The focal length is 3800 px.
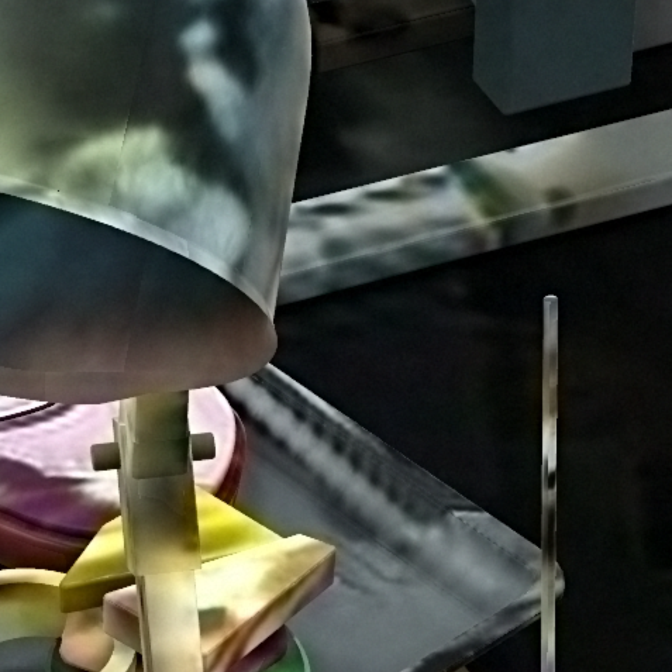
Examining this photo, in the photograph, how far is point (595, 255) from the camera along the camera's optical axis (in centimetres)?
262.0

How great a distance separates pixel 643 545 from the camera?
2377mm

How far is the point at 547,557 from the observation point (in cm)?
117.9

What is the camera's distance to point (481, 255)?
261.9cm

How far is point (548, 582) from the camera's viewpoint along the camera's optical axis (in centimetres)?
118.4

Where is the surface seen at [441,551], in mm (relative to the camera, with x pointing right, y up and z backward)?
(37, -76, -1345)

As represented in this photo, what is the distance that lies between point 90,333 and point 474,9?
1.96 m

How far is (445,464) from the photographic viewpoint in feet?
8.00

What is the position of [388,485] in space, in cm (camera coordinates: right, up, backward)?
(1.9, -5.4, -136.2)

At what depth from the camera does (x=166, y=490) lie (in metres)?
1.10

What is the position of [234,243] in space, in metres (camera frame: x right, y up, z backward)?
(-0.021, 0.019, -0.788)

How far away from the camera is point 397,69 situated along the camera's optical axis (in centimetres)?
280.2

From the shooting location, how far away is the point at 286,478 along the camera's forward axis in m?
1.39
